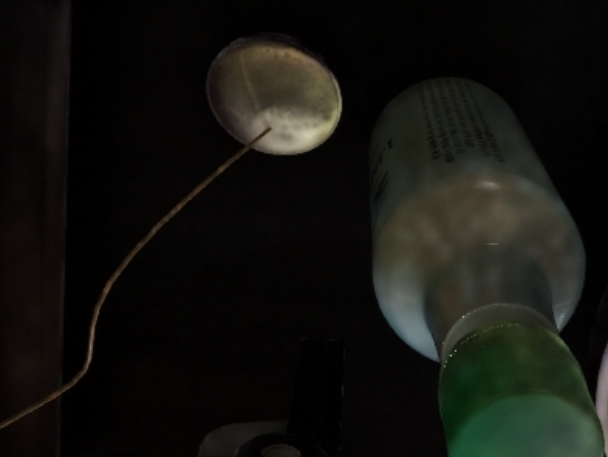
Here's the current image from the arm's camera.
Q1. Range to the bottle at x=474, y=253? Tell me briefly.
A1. It's 0.197 m away.

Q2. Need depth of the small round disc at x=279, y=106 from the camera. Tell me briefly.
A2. About 0.279 m from the camera.

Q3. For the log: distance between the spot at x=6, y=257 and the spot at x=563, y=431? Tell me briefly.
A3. 0.188 m

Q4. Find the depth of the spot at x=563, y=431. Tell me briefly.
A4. 0.152 m or so.

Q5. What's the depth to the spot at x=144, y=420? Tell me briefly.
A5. About 0.351 m from the camera.

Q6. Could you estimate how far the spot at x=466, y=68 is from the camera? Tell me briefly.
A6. It's roughly 0.297 m from the lens.

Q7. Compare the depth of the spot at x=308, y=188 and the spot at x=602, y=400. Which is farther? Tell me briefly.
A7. The spot at x=308, y=188 lies farther out.

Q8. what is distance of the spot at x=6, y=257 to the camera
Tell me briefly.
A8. I'd estimate 0.287 m.

